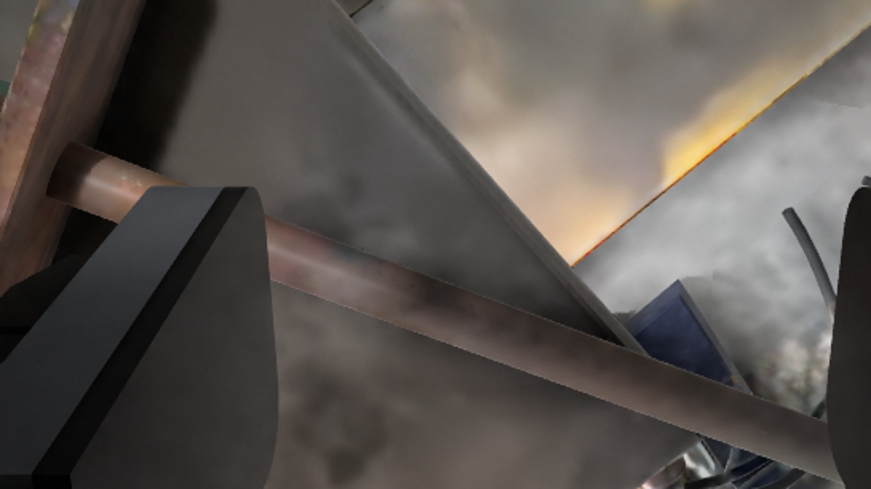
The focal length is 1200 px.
fingertips to the point at (75, 82):
132 mm
fingertips to the point at (465, 307):
134 mm
